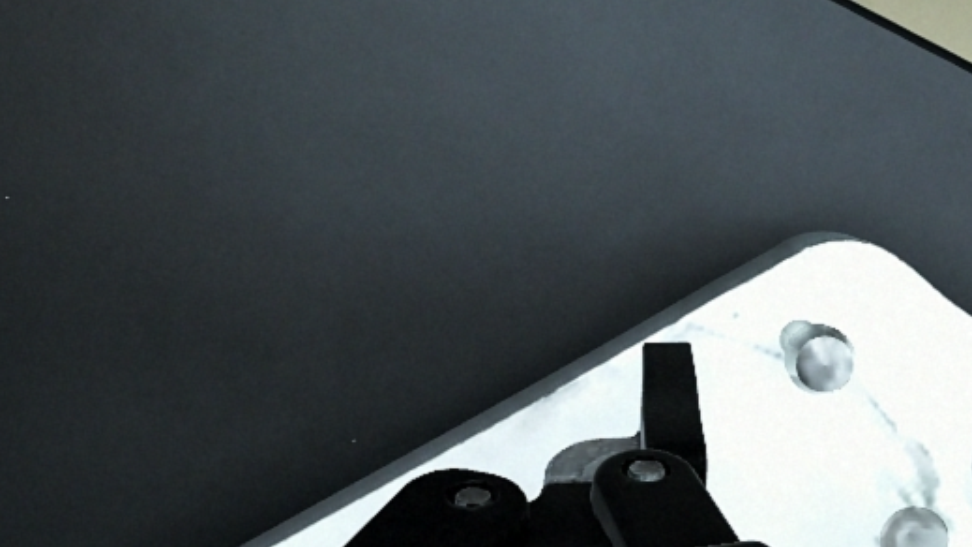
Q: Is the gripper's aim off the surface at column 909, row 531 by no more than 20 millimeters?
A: No.
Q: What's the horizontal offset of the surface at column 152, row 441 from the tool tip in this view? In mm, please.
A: Left by 130 millimeters.
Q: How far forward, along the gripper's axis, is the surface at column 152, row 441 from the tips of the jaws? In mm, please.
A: ~51 millimeters.
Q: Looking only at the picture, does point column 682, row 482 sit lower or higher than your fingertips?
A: Lower.
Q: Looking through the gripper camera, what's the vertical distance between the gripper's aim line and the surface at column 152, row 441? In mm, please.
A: Down by 34 millimeters.
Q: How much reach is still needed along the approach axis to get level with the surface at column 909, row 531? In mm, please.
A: ~32 millimeters.
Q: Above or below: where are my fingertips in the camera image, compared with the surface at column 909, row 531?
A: Above.
